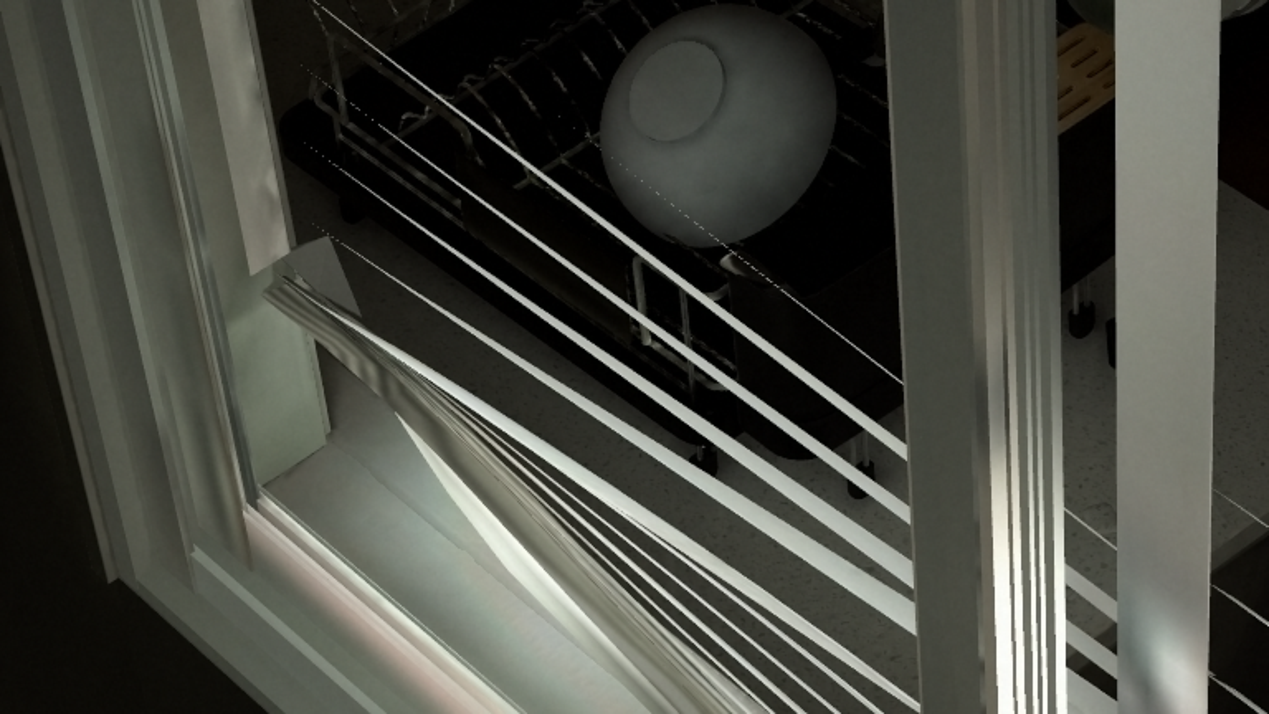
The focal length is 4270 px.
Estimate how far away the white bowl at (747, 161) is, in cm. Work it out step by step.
Actual span: about 15.3 cm
Opposite edges: (628, 211), (806, 33)
Span in the image = sqrt((806 - 628)^2 + (211 - 33)^2) = 252 px
Distance from the camera = focal length * actual span / span in the image = 4270 * 15.3 / 252 = 259.2 cm
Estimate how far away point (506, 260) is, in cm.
263.7
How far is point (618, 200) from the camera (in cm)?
263.9
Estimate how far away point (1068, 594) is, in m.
2.501
